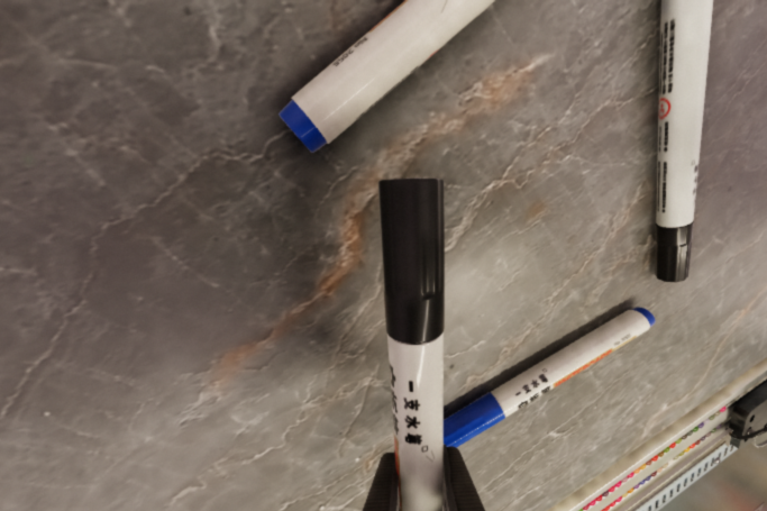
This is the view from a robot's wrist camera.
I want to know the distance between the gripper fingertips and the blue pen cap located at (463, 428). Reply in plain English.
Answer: The distance from the fingertips to the blue pen cap located at (463, 428) is 5.2 cm.
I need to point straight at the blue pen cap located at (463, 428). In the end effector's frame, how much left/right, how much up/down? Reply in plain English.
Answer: Aligning the claw with the blue pen cap located at (463, 428) in the gripper frame takes 2.4 cm right and 2.7 cm down.
